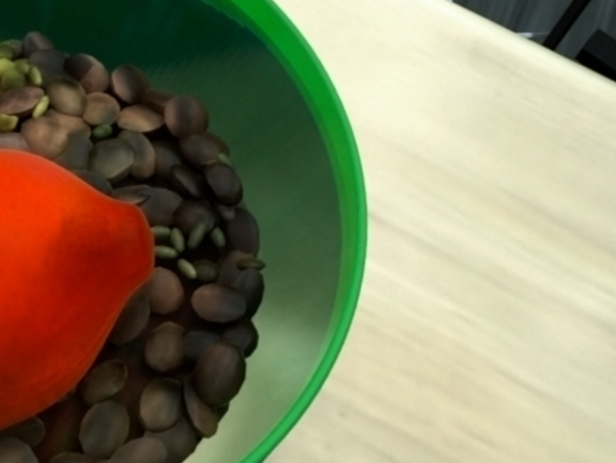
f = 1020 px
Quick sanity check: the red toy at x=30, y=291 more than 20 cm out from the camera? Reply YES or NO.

NO

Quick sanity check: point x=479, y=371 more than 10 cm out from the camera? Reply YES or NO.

YES

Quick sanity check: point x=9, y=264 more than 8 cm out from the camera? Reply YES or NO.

YES

